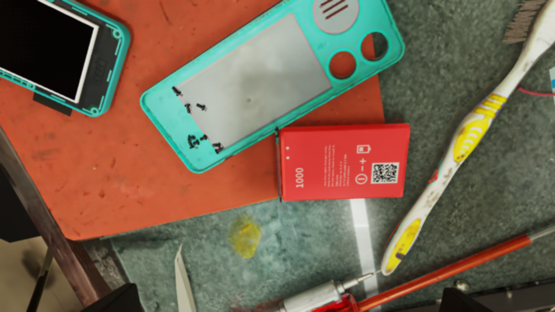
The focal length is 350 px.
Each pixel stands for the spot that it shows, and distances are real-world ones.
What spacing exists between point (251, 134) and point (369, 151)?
0.063m

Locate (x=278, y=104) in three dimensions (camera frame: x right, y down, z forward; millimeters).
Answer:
(1, -26, 176)

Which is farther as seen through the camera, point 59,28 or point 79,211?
point 79,211

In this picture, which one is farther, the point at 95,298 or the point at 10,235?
the point at 10,235

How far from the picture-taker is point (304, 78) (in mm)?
171

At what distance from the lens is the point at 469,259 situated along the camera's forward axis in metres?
0.210

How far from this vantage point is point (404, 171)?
0.606ft

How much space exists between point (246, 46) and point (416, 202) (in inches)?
4.91

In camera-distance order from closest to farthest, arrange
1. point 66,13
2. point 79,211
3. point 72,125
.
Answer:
point 66,13
point 72,125
point 79,211

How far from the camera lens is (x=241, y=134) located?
0.600ft

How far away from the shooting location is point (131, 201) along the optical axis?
20.4 centimetres

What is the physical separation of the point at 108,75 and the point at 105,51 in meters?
0.011

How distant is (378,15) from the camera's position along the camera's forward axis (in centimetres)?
15.9

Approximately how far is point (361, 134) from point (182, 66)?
9.5 centimetres

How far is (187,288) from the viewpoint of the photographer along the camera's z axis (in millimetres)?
229

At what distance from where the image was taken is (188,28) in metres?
0.166

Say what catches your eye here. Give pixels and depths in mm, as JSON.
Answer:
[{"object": "metal tweezers", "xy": [184, 292], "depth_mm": 222}, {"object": "teal back cover", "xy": [273, 86], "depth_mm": 173}, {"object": "red handled screwdriver", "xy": [410, 286], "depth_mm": 216}, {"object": "red battery", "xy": [356, 151], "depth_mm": 181}]

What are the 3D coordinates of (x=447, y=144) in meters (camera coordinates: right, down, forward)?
(0.089, -0.006, 0.183)
